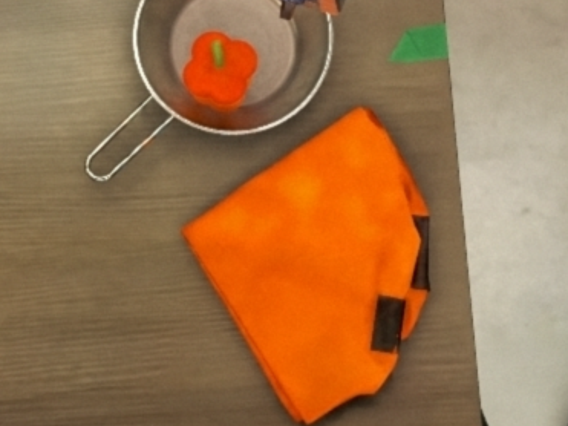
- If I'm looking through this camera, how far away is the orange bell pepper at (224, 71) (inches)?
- 36.9 inches
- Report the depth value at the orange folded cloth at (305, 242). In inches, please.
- 37.8 inches
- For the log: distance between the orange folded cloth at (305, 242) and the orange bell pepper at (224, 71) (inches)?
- 5.0 inches
